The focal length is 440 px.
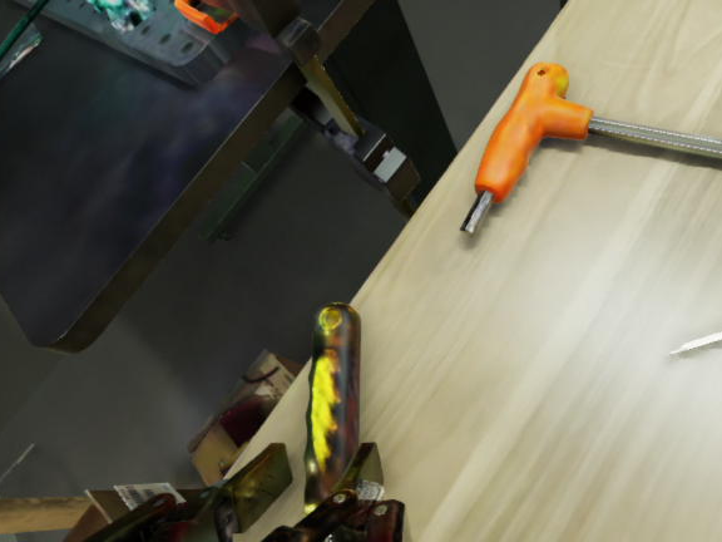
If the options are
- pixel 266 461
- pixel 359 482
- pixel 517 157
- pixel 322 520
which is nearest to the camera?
pixel 322 520

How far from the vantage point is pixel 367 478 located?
7.43 inches

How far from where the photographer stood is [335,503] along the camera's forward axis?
16.1 centimetres

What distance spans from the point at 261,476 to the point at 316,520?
2.42 inches

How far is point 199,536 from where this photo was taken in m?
0.170

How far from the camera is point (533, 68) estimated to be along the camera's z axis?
25.4cm

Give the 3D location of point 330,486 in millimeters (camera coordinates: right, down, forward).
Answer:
(-14, 102, 214)

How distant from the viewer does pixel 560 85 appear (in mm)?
246

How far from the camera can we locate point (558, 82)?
0.245 m

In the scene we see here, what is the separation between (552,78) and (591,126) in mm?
38

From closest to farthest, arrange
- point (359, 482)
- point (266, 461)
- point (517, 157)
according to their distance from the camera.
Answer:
point (359, 482) < point (266, 461) < point (517, 157)

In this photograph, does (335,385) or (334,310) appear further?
(334,310)

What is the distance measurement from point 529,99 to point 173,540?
0.261 metres

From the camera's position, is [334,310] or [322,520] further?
[334,310]

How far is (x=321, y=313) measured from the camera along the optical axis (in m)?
0.252

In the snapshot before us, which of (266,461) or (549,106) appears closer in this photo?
(266,461)

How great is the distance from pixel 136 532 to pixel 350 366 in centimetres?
10.9

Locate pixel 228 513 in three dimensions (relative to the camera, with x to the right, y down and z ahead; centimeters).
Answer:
(-5.4, 10.0, 19.1)

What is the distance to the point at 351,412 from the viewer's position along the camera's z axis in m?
0.227

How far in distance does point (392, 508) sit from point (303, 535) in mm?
30

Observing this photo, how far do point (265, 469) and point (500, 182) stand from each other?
18.5cm

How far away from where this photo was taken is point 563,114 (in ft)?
0.769

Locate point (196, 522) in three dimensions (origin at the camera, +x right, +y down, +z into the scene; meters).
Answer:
(-0.060, 0.092, 0.170)
